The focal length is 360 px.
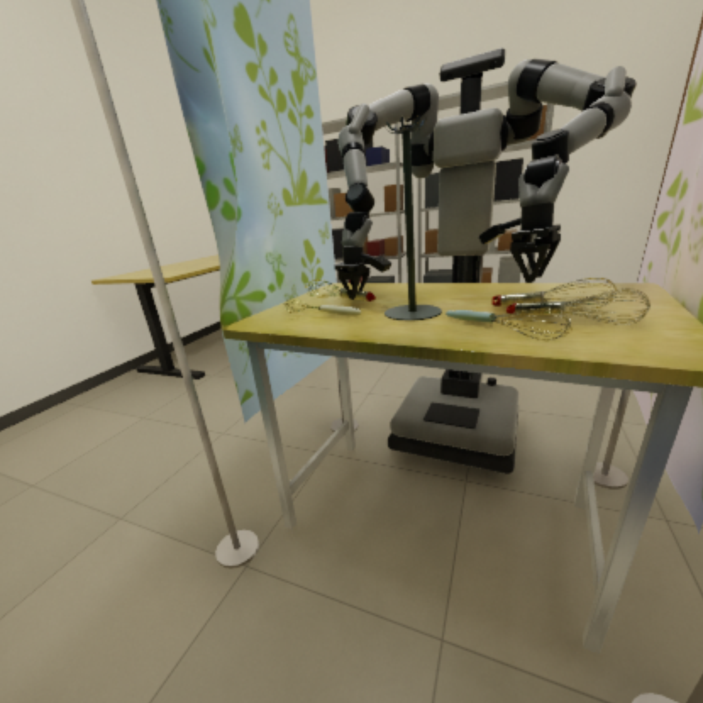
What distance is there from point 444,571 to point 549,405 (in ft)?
3.782

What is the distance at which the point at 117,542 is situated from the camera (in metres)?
1.176

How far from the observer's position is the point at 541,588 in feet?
3.152

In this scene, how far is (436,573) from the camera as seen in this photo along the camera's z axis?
101.6cm

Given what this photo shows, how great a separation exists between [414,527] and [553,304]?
2.718ft

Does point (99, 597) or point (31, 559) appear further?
point (31, 559)

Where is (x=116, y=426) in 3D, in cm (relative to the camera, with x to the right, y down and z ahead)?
(-136.3, 44.4, 195.1)

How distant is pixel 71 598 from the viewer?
98.9 cm

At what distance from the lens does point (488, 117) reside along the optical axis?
1.101 metres

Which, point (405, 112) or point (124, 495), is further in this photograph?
point (124, 495)

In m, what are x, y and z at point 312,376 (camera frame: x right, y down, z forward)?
(-0.274, 0.192, 2.386)

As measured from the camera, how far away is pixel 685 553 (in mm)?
1042

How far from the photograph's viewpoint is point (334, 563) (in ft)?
3.484

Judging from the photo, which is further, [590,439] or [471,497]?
[471,497]

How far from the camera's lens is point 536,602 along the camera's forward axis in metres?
0.927

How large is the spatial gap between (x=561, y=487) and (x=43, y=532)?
1941mm

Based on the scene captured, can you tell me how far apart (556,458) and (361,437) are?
0.813 m
